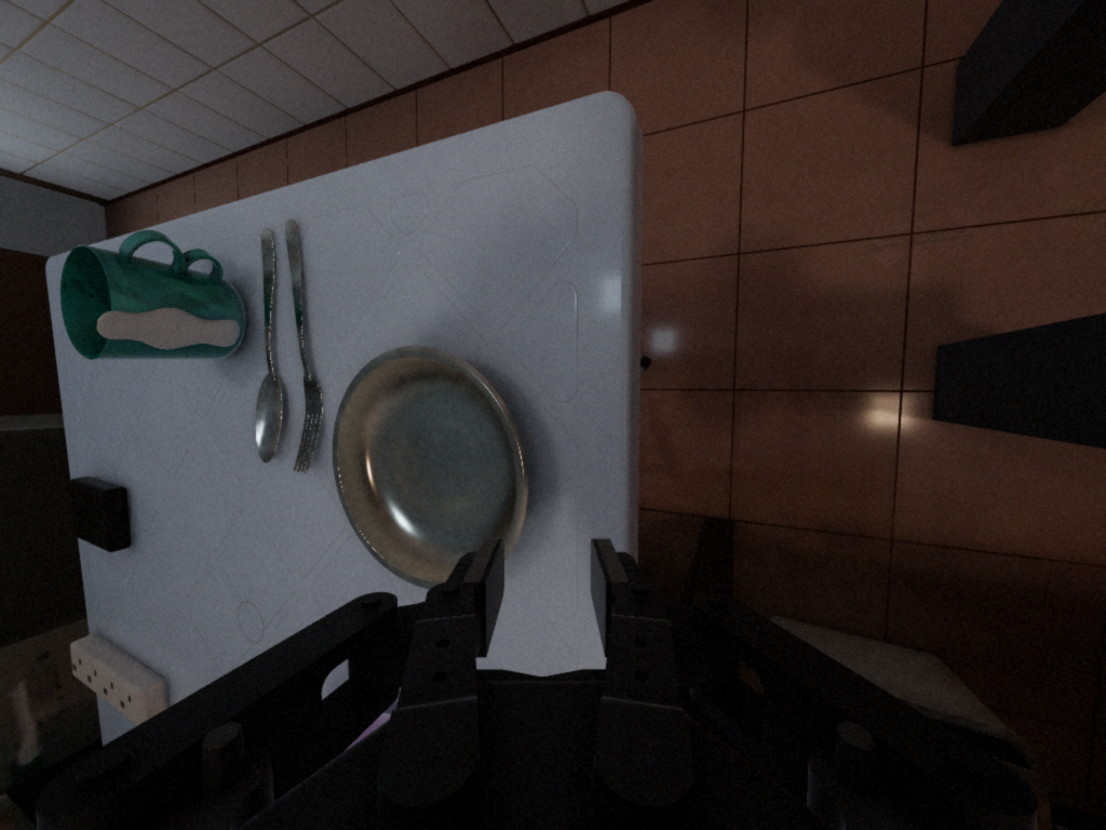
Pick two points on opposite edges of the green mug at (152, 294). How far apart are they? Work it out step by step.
Real span ~ 10.1 cm
Edges: (152, 230), (152, 359)
Span in pixels = 359 - 230 = 129 px
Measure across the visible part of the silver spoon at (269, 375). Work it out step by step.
Real span ~ 20.7 cm
Edges: (269, 228), (269, 461)
Span in pixels = 461 - 228 = 233 px
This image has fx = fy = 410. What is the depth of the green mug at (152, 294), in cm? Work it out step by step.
Distance from the camera = focal length * real span / span in pixels = 410 * 10.1 / 129 = 32.1 cm
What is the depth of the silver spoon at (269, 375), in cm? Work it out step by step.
Distance from the camera = focal length * real span / span in pixels = 410 * 20.7 / 233 = 36.4 cm
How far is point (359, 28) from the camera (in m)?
1.013
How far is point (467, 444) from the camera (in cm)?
29.1
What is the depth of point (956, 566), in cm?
77.9
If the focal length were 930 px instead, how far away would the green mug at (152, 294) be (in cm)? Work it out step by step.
Distance from the camera = focal length * real span / span in pixels = 930 * 10.1 / 129 = 72.8 cm
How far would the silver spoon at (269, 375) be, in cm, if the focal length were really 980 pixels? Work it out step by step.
Distance from the camera = focal length * real span / span in pixels = 980 * 20.7 / 233 = 87.1 cm
